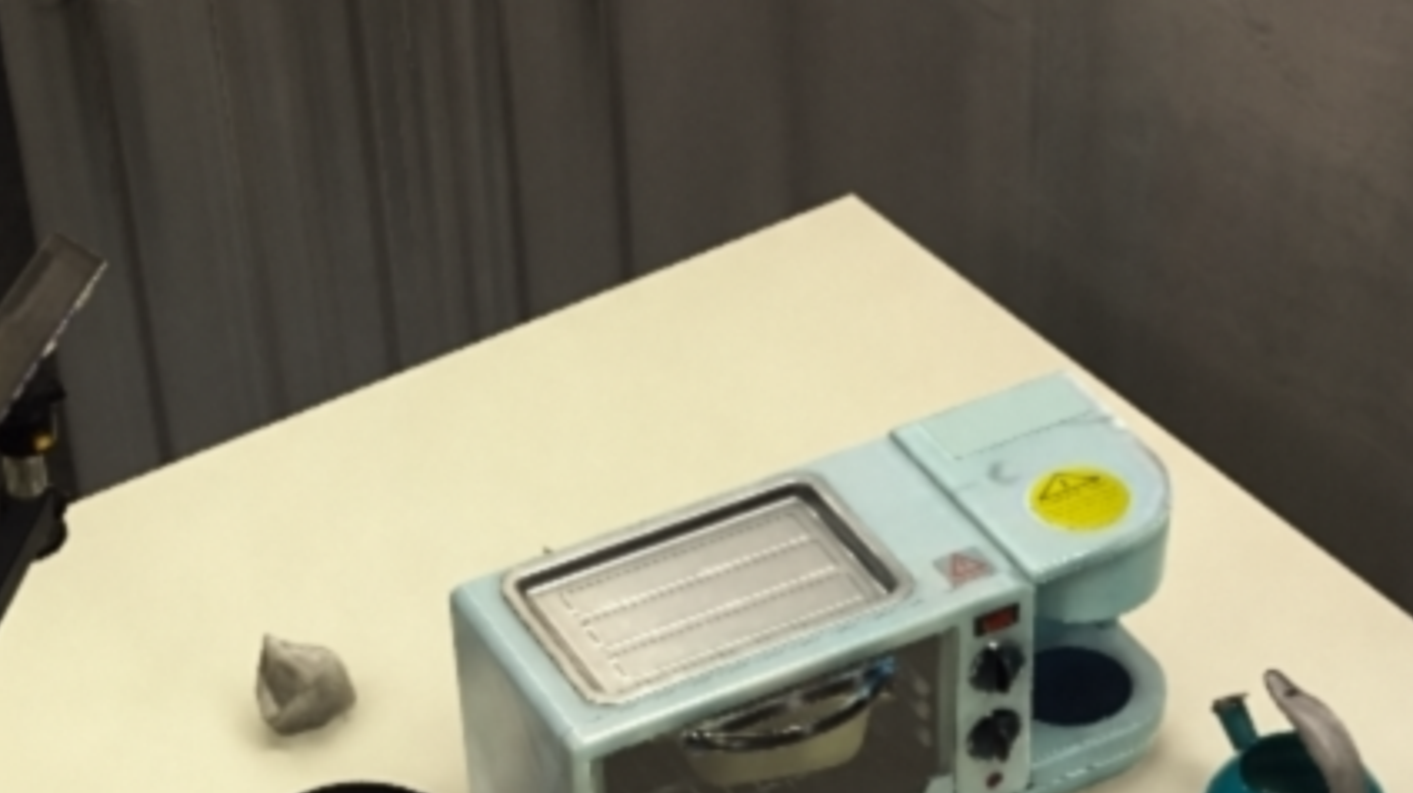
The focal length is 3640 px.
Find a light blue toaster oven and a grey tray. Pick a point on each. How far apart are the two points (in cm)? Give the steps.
Light blue toaster oven: at (888, 728), depth ≈ 227.0 cm
Grey tray: at (701, 554), depth ≈ 230.4 cm
Offset in the image plane ≈ 15.9 cm
Depth offset = 230.4 - 227.0 = 3.4 cm
Straight-line distance = √(offset in the image plane² + depth offset²) = √(15.9² + 3.4²) = 16.3 cm
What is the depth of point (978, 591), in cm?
224.0
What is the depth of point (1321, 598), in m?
2.520
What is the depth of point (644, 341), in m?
2.828
